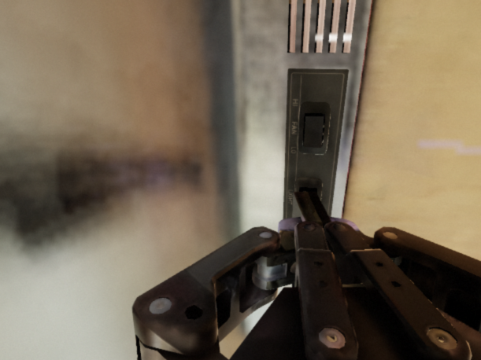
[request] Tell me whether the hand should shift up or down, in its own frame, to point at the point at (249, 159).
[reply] up
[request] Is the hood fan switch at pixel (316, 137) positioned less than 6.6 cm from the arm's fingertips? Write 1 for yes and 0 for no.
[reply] 1
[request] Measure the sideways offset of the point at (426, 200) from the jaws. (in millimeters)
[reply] 75 mm to the right
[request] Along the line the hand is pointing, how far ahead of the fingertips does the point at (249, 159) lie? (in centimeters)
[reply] 2.2 cm
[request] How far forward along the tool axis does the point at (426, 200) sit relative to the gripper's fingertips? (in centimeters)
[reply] 0.9 cm
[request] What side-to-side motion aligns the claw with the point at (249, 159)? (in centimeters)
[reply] 3.0 cm to the left
